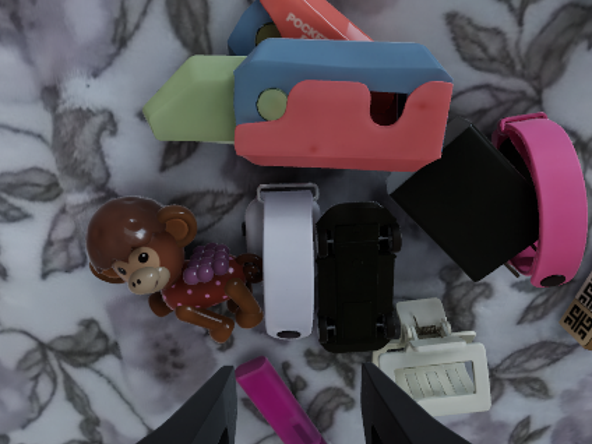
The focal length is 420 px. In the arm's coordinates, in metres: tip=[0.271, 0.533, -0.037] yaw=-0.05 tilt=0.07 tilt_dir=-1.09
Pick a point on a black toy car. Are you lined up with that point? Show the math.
Black toy car: pixel (344, 285)
Spot straight below the gripper: (291, 280)
Error right in the image ≈ 0.023 m
Error up in the image ≈ -0.016 m
Image right, in the arm's axes = (cos(yaw), sin(yaw)) = (cos(-0.05), sin(-0.05)) = (0.999, -0.050)
Image up, in the arm's axes = (-sin(yaw), cos(yaw)) = (0.050, 0.999)
Move = error right × image right + error up × image up = 0.023 × (0.999, -0.050) + (-0.016) × (0.050, 0.999) = (0.022, -0.017) m
Target = tip + move = (0.271, 0.533) + (0.022, -0.017) = (0.293, 0.516) m
Length of the move = √(0.022² + (-0.017)²) = 0.028 m
Lined up (within 0.02 m)? 0.028 ≥ 0.02, so no
